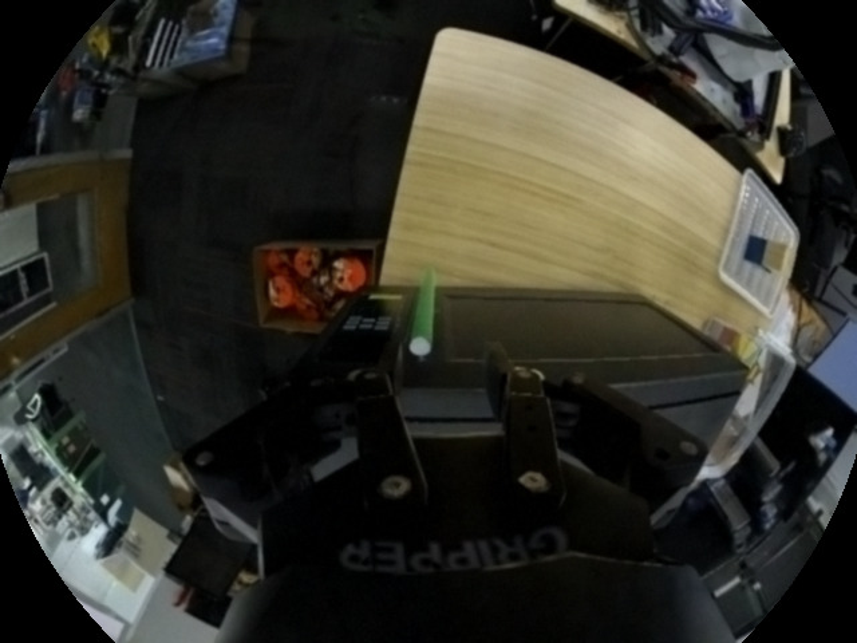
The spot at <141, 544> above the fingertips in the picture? no
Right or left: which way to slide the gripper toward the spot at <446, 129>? right
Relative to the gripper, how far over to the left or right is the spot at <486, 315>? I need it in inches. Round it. 2 inches to the right
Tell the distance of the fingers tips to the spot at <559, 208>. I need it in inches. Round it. 13 inches
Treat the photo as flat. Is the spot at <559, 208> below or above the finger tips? above
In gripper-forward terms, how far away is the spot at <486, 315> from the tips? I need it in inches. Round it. 7 inches
